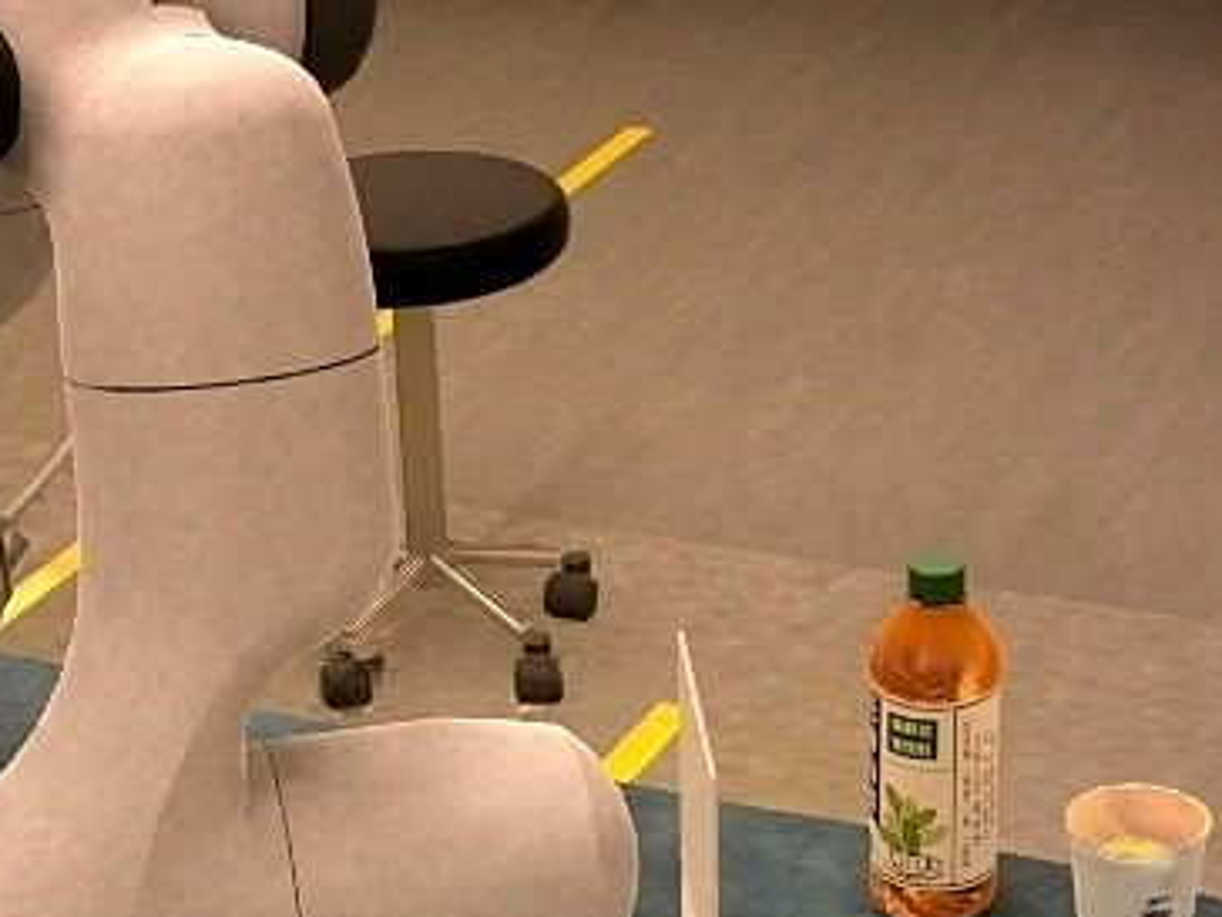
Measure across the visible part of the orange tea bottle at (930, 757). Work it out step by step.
Real size: about 6.5 cm
Endpoints: (869, 757), (996, 757)
Apparent size = 996 - 869 = 127 px
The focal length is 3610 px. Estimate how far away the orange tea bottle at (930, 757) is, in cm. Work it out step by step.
Depth = focal length * real size / apparent size = 3610 * 6.5 / 127 = 184.8 cm
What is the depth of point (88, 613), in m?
1.247
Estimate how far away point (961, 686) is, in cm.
184.6
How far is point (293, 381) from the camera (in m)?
1.201
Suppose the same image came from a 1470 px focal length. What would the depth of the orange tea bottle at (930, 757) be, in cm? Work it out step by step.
Depth = focal length * real size / apparent size = 1470 * 6.5 / 127 = 75.2 cm
